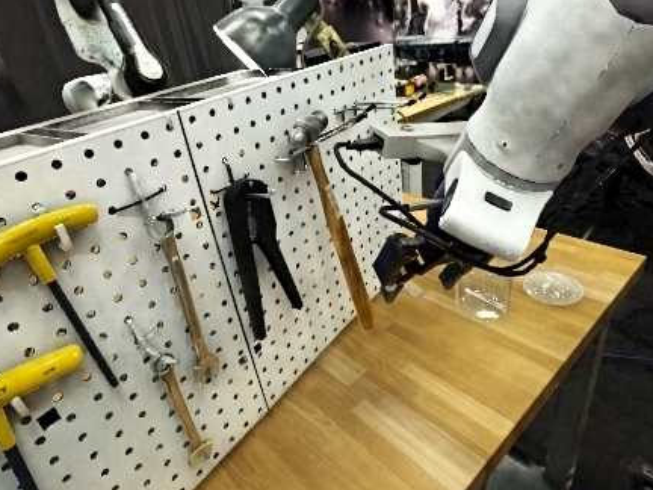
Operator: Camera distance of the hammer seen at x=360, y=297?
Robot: 59.4 cm
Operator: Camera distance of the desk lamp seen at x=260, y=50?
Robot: 66.5 cm
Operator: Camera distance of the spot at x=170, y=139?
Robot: 39.3 cm
